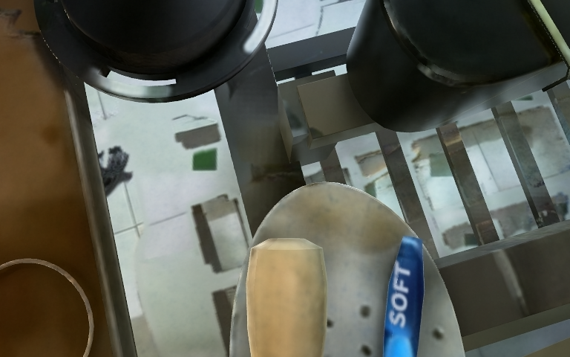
**Question:** Note to self: check how much farther the rubber band seen at (87, 347) is from the camera than the wooden handled awl seen at (289, 332).
**Answer:** ~1.3 inches.

**Question:** Along the viewing direction, how far away is the blue toothbrush seen at (407, 292)?
**Answer:** ~3.9 inches.

**Question:** Distance from the blue toothbrush seen at (407, 292) to the rubber band seen at (87, 347)?
**Answer:** ~4.3 inches.

